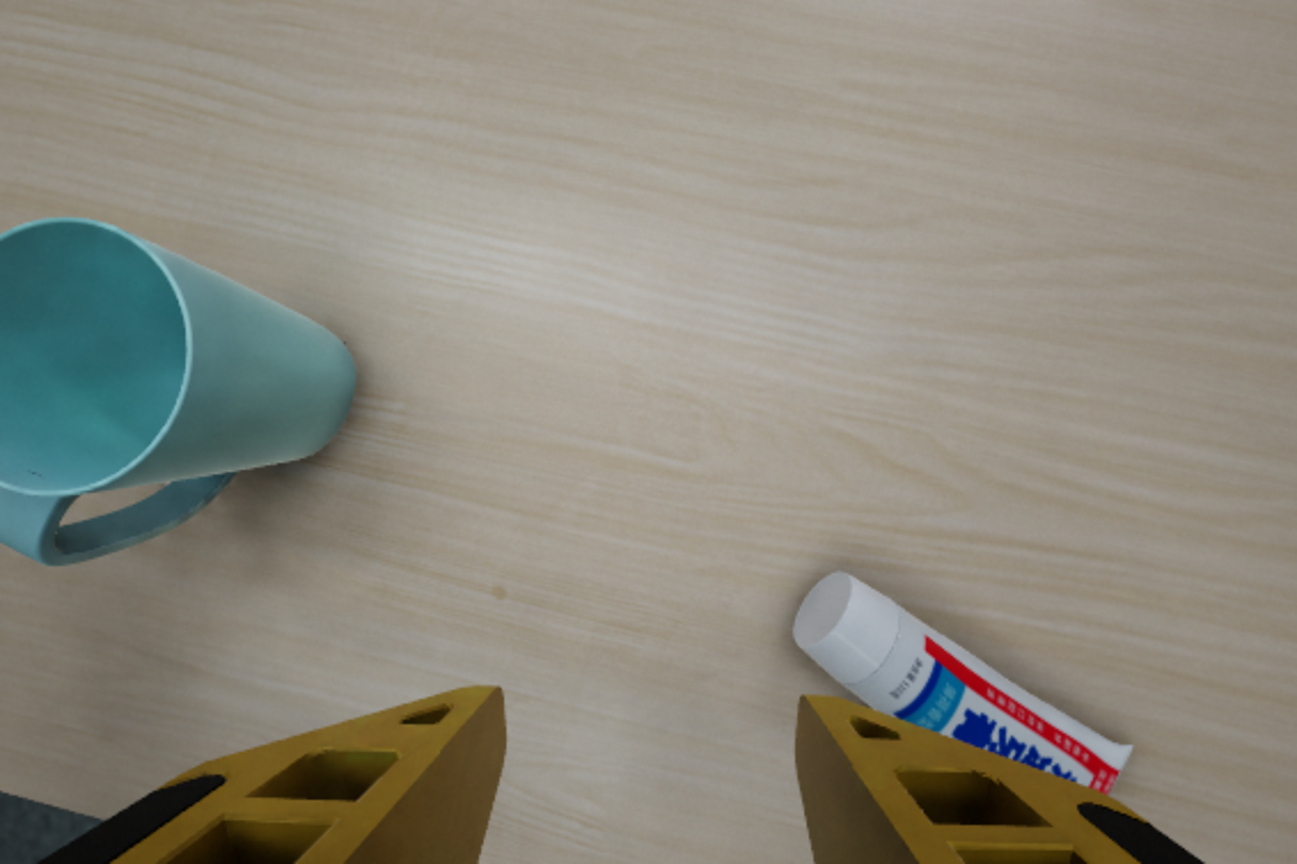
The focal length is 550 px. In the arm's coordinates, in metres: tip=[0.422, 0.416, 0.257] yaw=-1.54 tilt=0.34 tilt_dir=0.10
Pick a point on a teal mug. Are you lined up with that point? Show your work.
Teal mug: at (44, 370)
Where the gripper would land: (668, 532)
Gap right in the picture ~ -0.230 m
Gap up in the picture ~ 0.066 m
Picture right, in the arm's axes = (cos(yaw), sin(yaw)) = (cos(-1.54), sin(-1.54)) = (0.031, -1.000)
Picture up, in the arm's axes = (-sin(yaw), cos(yaw)) = (1.000, 0.031)
Move = gap right * picture right + gap up * picture up = -0.230 * (0.031, -1.000) + 0.066 * (1.000, 0.031) = (0.059, 0.232) m
New position = tip + move = (0.422, 0.416) + (0.059, 0.232) = (0.481, 0.648) m
Length of the move = sqrt(0.059**2 + 0.232**2) = 0.239 m
Lined up (within 0.02 m)? 0.239 >= 0.02, so no
